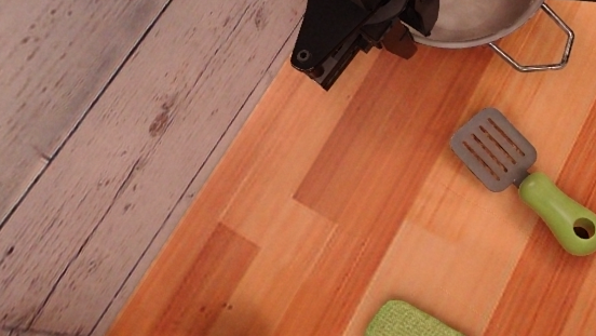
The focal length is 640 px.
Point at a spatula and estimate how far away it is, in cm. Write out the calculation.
Position in the image: (534, 193)
Endpoints: (467, 121), (590, 253)
Apparent span = sqrt((590 - 467)^2 + (253 - 121)^2) = 180 px
Actual span ≈ 8.7 cm
Distance = focal length * actual span / apparent span = 640 * 8.7 / 180 = 30.9 cm
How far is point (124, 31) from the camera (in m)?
0.254
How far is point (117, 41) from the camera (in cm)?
25.2
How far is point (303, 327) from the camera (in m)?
0.319
